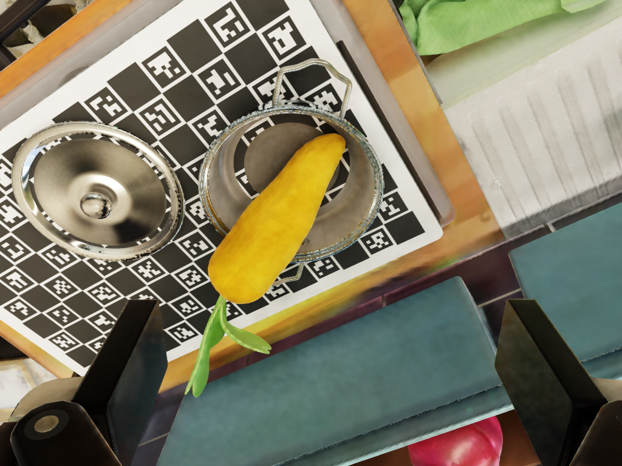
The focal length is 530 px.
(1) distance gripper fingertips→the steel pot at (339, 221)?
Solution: 177 mm
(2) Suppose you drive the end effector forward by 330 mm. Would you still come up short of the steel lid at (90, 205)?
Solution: no
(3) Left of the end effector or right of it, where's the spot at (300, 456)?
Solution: left
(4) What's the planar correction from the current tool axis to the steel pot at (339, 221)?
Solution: right by 12 mm / down by 54 mm
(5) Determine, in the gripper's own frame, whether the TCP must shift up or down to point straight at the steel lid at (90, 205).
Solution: down
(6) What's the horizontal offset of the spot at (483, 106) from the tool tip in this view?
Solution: right by 102 mm
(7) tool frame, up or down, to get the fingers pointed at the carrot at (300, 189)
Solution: down
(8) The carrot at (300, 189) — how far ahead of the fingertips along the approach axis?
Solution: 139 mm
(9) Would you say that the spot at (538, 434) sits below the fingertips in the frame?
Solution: yes
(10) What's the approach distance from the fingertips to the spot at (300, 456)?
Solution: 91 mm
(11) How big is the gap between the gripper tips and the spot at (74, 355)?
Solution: 327 mm
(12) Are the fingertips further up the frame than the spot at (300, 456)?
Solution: yes
